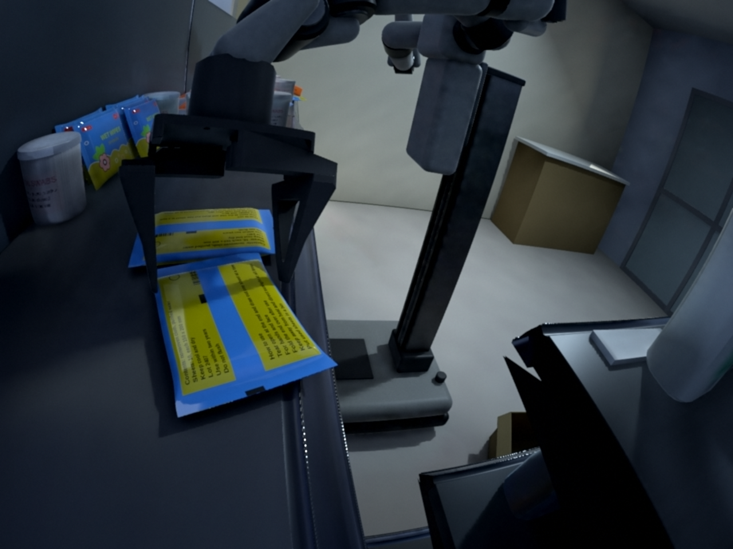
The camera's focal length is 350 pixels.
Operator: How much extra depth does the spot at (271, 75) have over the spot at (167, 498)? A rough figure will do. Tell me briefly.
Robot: 3 inches, approximately.
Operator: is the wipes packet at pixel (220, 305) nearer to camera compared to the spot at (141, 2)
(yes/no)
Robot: yes
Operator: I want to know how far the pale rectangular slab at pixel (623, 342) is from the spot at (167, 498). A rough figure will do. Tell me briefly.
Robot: My estimate is 11 inches.
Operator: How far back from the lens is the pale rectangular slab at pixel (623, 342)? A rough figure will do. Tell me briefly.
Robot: Approximately 8 inches.
